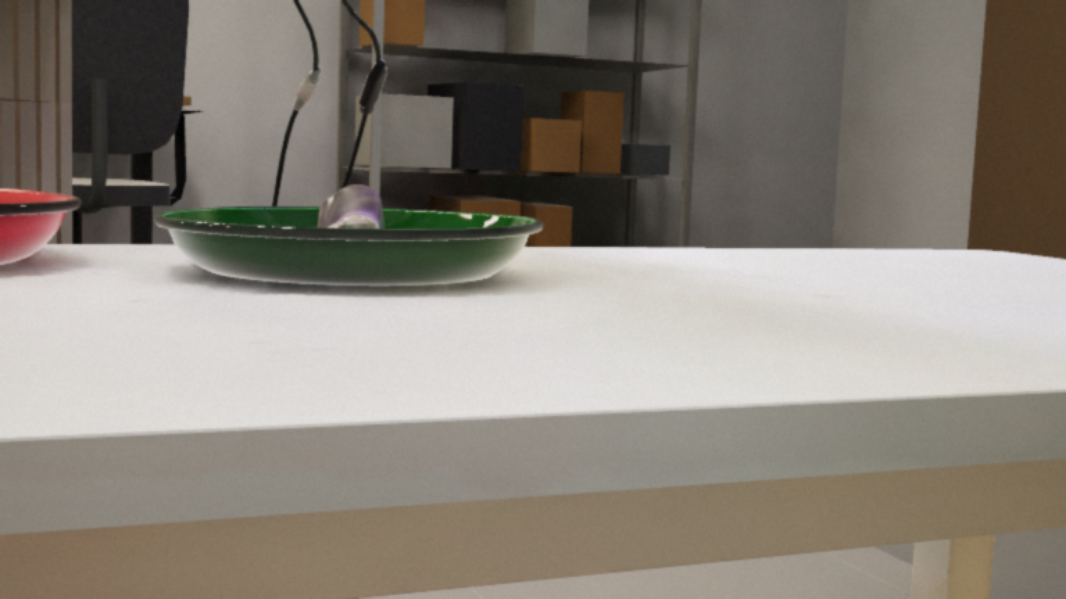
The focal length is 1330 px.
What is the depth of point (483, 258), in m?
0.726
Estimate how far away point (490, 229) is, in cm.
71.0
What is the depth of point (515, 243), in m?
0.749
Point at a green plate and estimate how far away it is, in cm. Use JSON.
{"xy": [493, 236], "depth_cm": 71.2}
